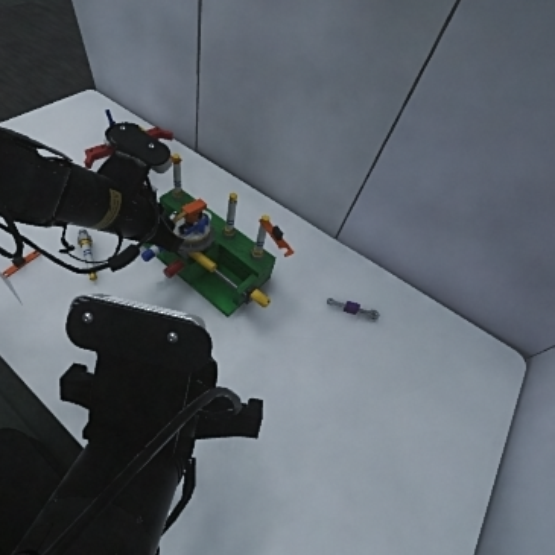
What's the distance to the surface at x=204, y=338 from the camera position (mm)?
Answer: 179 mm
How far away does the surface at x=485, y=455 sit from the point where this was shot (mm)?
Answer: 542 mm
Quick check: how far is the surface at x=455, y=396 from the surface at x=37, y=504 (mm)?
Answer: 981 mm
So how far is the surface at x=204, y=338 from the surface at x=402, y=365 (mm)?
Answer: 499 mm
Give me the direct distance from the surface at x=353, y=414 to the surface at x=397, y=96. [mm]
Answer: 464 mm
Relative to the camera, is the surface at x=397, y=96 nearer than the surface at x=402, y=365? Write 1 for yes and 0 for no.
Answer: 1
